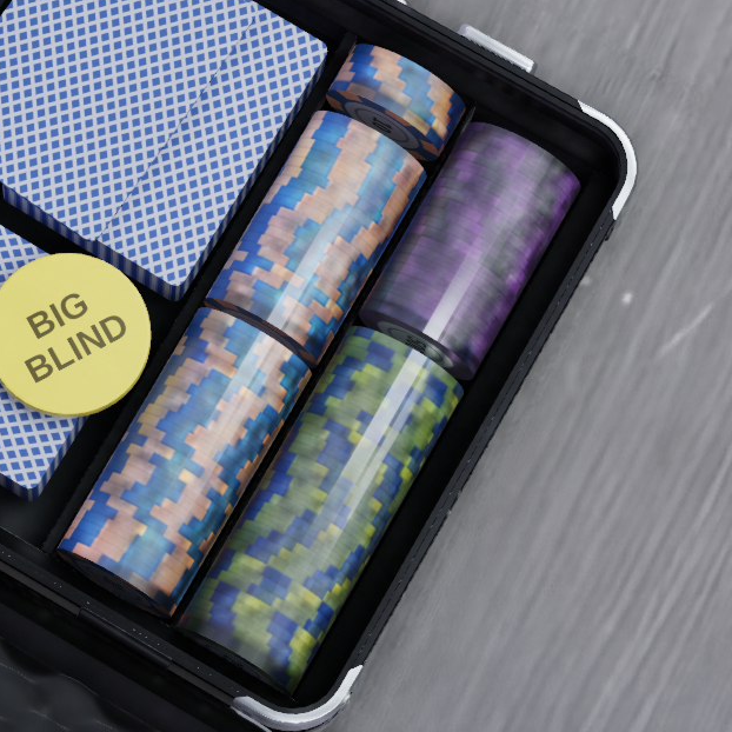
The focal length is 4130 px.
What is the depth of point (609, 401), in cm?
125.1
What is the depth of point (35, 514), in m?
1.240
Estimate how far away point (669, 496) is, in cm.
124.2
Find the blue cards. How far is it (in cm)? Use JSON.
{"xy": [97, 34], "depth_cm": 125.9}
